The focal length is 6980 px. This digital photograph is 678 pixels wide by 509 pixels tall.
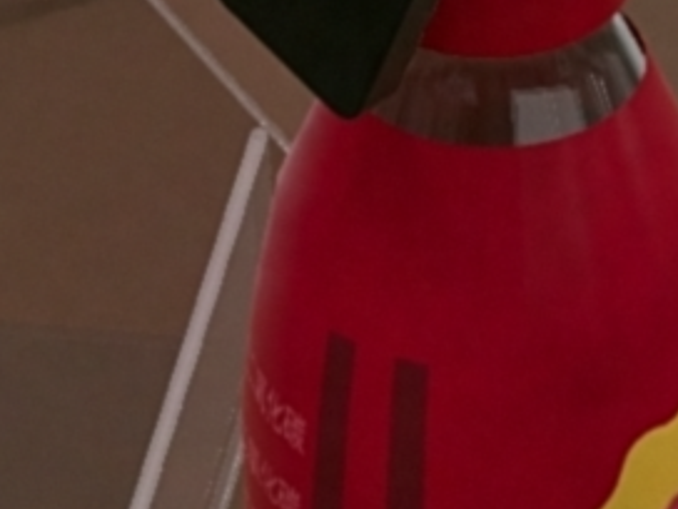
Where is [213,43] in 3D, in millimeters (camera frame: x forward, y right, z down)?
(1084, -20, -33)

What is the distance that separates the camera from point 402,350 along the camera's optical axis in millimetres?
752

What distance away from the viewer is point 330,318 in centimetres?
75.6

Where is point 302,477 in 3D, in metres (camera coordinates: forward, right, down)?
(0.768, -0.004, 0.025)

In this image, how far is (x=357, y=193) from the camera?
0.751 m

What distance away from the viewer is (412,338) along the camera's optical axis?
75.1 cm

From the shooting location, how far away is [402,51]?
718 millimetres

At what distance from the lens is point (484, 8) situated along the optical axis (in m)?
0.735

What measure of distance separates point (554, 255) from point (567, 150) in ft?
0.037

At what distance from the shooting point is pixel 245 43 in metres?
1.084

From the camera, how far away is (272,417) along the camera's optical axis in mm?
770

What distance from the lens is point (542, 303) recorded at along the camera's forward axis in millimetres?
748

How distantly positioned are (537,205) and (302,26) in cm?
3.9

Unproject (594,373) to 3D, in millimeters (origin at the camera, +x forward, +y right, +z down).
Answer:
(753, 28, 13)

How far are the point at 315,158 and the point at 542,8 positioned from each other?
3.6cm
